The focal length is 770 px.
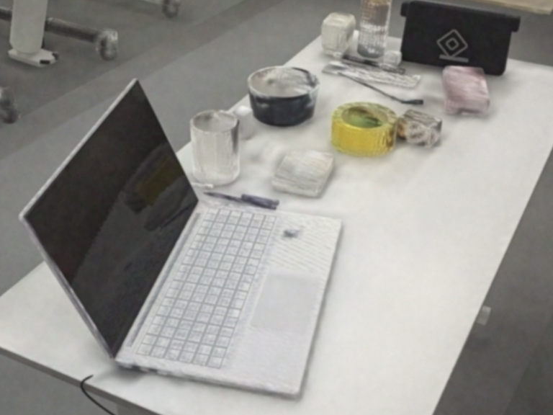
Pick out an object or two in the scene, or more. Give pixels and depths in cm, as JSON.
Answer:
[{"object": "pink packet", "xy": [464, 88], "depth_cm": 153.9}, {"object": "black case", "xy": [487, 29], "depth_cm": 162.3}, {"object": "whitish block", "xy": [292, 171], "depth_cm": 130.3}, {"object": "laptop", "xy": [100, 233], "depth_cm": 98.2}, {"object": "yellow tape roll", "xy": [376, 131], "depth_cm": 136.8}, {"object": "dark bowl", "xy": [281, 92], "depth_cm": 156.5}]

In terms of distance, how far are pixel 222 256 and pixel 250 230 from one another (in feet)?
0.252

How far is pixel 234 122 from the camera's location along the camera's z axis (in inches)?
51.19

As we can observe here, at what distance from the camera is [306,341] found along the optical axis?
990 millimetres

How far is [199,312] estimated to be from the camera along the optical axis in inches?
40.53

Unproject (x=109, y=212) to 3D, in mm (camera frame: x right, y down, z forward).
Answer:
(-220, 7, 1008)

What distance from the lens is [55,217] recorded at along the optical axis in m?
0.906

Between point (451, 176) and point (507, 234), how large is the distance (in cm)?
17.4

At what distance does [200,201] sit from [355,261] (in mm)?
275

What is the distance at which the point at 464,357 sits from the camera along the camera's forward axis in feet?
6.337

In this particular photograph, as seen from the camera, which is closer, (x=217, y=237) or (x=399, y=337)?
(x=399, y=337)

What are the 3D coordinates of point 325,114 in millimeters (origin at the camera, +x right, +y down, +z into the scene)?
(96, -184, 1526)

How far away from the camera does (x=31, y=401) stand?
1.779 metres

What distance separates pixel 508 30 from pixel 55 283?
1.063 meters

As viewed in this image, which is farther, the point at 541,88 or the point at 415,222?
the point at 541,88

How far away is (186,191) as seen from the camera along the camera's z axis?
1.214 m

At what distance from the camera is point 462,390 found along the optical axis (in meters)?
1.840

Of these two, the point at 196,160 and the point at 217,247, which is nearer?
the point at 217,247
